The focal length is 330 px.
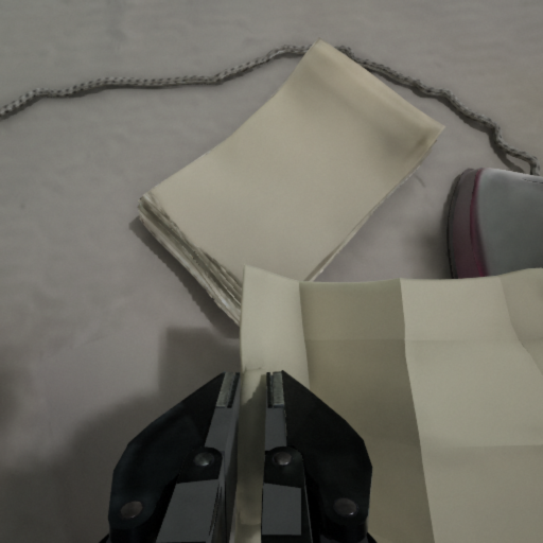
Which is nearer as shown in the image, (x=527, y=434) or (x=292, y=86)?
(x=527, y=434)

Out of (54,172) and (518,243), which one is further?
(54,172)

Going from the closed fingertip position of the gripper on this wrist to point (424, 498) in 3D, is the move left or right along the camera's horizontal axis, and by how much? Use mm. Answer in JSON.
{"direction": "right", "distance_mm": 51}

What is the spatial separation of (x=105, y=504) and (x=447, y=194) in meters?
0.327

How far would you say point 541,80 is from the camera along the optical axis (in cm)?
29.9

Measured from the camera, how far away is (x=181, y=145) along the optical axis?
28.0 centimetres

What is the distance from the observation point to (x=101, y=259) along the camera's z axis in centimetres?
25.1

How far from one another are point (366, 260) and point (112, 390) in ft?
0.665

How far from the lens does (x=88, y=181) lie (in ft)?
0.885

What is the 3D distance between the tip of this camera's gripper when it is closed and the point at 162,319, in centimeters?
14.9

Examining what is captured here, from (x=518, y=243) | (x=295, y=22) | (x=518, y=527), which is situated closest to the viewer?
(x=518, y=527)

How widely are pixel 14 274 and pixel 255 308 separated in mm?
223

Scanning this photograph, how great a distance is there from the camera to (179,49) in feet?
1.018

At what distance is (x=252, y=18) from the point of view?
0.321m

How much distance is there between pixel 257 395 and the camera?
0.341ft

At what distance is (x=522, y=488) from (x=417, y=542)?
0.034 metres

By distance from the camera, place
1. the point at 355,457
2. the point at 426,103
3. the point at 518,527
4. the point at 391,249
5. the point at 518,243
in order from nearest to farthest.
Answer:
1. the point at 355,457
2. the point at 518,527
3. the point at 518,243
4. the point at 391,249
5. the point at 426,103

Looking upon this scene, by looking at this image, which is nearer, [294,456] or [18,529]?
[294,456]

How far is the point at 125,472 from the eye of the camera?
0.214 ft

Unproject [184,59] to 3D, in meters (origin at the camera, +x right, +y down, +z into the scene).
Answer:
(-0.081, -0.197, 0.306)

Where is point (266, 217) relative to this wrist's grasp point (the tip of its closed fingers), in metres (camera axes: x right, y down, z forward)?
(0.003, -0.083, 0.110)

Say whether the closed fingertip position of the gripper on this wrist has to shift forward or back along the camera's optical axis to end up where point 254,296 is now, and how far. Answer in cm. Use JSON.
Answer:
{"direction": "forward", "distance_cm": 2.0}

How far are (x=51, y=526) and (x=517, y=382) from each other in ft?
0.863

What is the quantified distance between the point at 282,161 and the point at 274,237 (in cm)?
6.1

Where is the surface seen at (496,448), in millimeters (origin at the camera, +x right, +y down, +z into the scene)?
(65, 51, 95)

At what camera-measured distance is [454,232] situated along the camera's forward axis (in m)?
0.246

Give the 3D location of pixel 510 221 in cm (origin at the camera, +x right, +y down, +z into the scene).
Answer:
(15.0, -3.2, 20.7)
